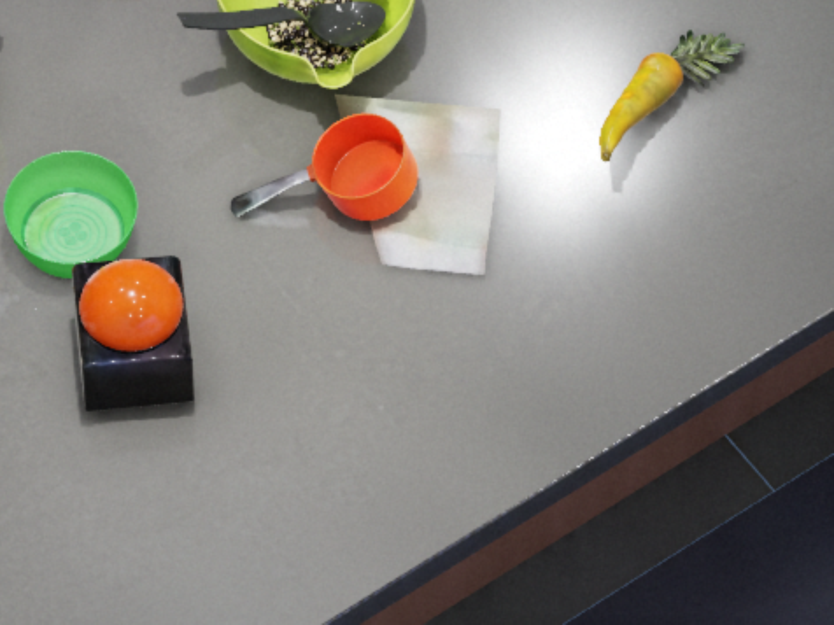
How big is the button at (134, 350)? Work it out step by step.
True size: about 13.6 cm
Opposite edges: (125, 259), (140, 406)
Size in the image = sqrt((140 - 125)^2 + (406 - 259)^2) = 148 px
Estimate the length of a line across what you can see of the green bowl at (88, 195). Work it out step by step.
True size: about 11.7 cm
Opposite edges: (12, 235), (133, 185)
Size in the image = sqrt((133 - 12)^2 + (235 - 185)^2) = 131 px
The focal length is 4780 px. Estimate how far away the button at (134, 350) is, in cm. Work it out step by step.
Distance = focal length * true size / size in the image = 4780 * 13.6 / 148 = 439.2 cm
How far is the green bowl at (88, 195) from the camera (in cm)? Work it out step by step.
Distance = focal length * true size / size in the image = 4780 * 11.7 / 131 = 426.9 cm
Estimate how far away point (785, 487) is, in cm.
516.8
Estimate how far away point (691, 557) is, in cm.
512.3
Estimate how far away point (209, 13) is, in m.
4.293
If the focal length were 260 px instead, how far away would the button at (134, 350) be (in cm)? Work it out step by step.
Distance = focal length * true size / size in the image = 260 * 13.6 / 148 = 23.9 cm
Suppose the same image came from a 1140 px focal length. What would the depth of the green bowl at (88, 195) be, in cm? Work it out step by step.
Distance = focal length * true size / size in the image = 1140 * 11.7 / 131 = 101.8 cm
